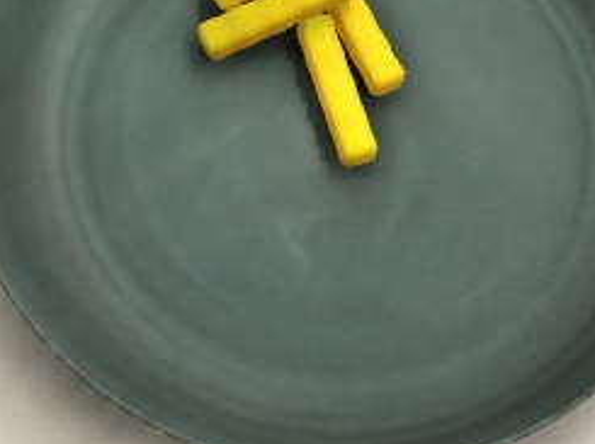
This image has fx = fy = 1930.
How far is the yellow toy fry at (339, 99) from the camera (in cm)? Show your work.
Actual size: about 5.4 cm
Endpoints: (311, 17), (361, 163)
Size in pixels = sqrt((361 - 311)^2 + (163 - 17)^2) = 154 px
Distance from the camera = focal length * actual size / size in pixels = 1930 * 5.4 / 154 = 67.7 cm
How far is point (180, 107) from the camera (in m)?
0.656
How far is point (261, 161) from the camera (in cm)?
64.9
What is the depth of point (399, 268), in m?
0.635
